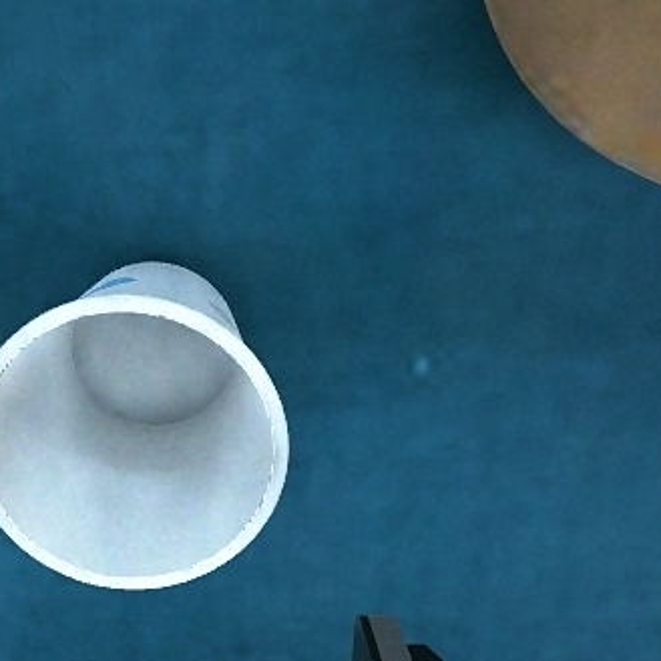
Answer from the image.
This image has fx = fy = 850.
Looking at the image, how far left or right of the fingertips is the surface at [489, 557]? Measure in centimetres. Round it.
11 centimetres right.
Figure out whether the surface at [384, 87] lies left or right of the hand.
Right.
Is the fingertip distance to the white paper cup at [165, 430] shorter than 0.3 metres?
Yes.
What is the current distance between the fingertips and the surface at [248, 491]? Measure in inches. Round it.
About 2 inches.
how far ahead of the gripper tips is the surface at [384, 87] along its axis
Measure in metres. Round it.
About 0.12 metres.
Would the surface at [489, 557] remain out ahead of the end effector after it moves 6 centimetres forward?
Yes.
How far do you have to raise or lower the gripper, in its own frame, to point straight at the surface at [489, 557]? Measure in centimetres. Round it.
5 centimetres down.
